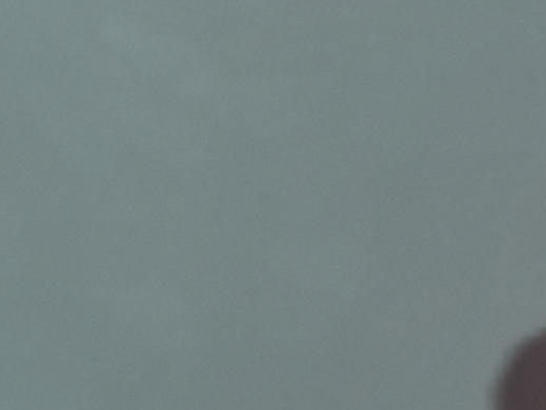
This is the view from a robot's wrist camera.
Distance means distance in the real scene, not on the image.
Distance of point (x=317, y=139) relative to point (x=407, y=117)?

0.9cm

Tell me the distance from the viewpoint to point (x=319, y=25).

7.9cm

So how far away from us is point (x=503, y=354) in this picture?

5.2cm

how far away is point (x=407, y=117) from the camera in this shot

7.0cm

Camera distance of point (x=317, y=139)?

6.6cm

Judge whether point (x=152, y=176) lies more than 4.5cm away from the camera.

yep

